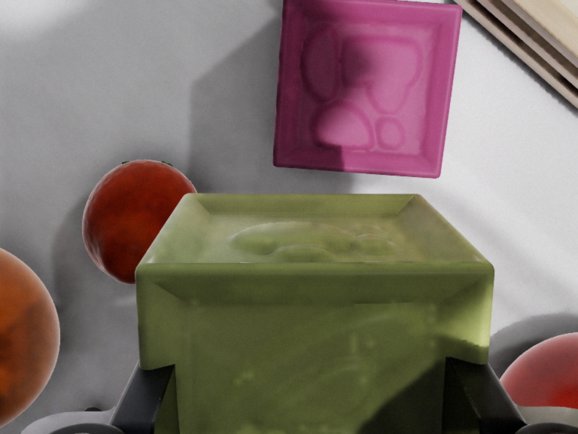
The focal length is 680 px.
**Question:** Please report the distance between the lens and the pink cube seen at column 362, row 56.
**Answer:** 21.0 cm

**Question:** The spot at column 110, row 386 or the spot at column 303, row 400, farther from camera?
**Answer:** the spot at column 110, row 386

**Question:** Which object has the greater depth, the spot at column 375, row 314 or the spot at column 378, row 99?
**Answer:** the spot at column 378, row 99

